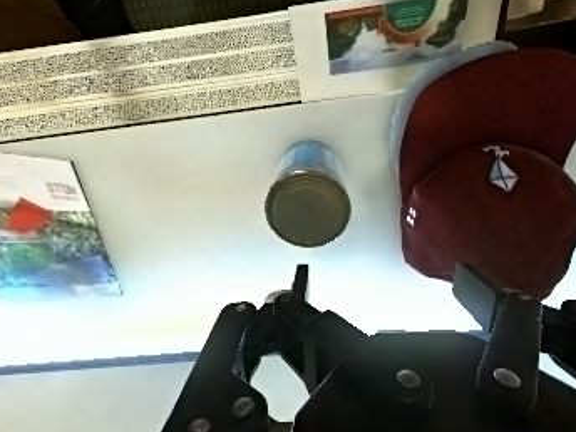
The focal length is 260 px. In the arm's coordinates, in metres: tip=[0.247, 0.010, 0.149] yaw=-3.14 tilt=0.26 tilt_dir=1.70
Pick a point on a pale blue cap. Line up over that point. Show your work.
Pale blue cap: pixel (456, 57)
Spot straight below the gripper: (347, 173)
Error right in the image ≈ 0.094 m
Error up in the image ≈ 0.117 m
Image right, in the arm's axes = (cos(yaw), sin(yaw)) = (cos(-3.14), sin(-3.14)) = (-1.000, -0.002)
Image up, in the arm's axes = (-sin(yaw), cos(yaw)) = (0.002, -1.000)
Move = error right × image right + error up × image up = 0.094 × (-1.000, -0.002) + 0.117 × (0.002, -1.000) = (-0.094, -0.117) m
New position = tip + move = (0.247, 0.010) + (-0.094, -0.117) = (0.153, -0.107) m
Distance to move = √((-0.094)² + (-0.117)²) = 0.150 m
Lined up to begin with (within 0.02 m)? 0.150 ≥ 0.02, so no
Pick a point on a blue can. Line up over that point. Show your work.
Blue can: pixel (310, 174)
Spot straight below the gripper: (347, 173)
Error right in the image ≈ -0.043 m
Error up in the image ≈ 0.039 m
Image right, in the arm's axes = (cos(yaw), sin(yaw)) = (cos(-3.14), sin(-3.14)) = (-1.000, -0.002)
Image up, in the arm's axes = (-sin(yaw), cos(yaw)) = (0.002, -1.000)
Move = error right × image right + error up × image up = -0.043 × (-1.000, -0.002) + 0.039 × (0.002, -1.000) = (0.043, -0.039) m
New position = tip + move = (0.247, 0.010) + (0.043, -0.039) = (0.290, -0.029) m
Distance to move = √(0.043² + (-0.039)²) = 0.058 m
Lined up to begin with (within 0.02 m)? 0.058 ≥ 0.02, so no
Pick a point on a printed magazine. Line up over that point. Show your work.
Printed magazine: pixel (46, 218)
Spot straight below the gripper: (347, 173)
Error right in the image ≈ -0.400 m
Error up in the image ≈ -0.049 m
Image right, in the arm's axes = (cos(yaw), sin(yaw)) = (cos(-3.14), sin(-3.14)) = (-1.000, -0.002)
Image up, in the arm's axes = (-sin(yaw), cos(yaw)) = (0.002, -1.000)
Move = error right × image right + error up × image up = -0.400 × (-1.000, -0.002) + (-0.049) × (0.002, -1.000) = (0.400, 0.050) m
New position = tip + move = (0.247, 0.010) + (0.400, 0.050) = (0.647, 0.060) m
Distance to move = √(0.400² + 0.050²) = 0.403 m
Lined up to begin with (within 0.02 m)? 0.403 ≥ 0.02, so no
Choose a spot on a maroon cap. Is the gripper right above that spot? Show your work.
Maroon cap: pixel (498, 208)
Spot straight below the gripper: (347, 173)
Error right in the image ≈ 0.127 m
Error up in the image ≈ 0.000 m
Image right, in the arm's axes = (cos(yaw), sin(yaw)) = (cos(-3.14), sin(-3.14)) = (-1.000, -0.002)
Image up, in the arm's axes = (-sin(yaw), cos(yaw)) = (0.002, -1.000)
Move = error right × image right + error up × image up = 0.127 × (-1.000, -0.002) + 0.000 × (0.002, -1.000) = (-0.127, 0.000) m
New position = tip + move = (0.247, 0.010) + (-0.127, 0.000) = (0.120, 0.010) m
Distance to move = √((-0.127)² + 0.000²) = 0.127 m
Lined up (within 0.02 m)? 0.127 ≥ 0.02, so no
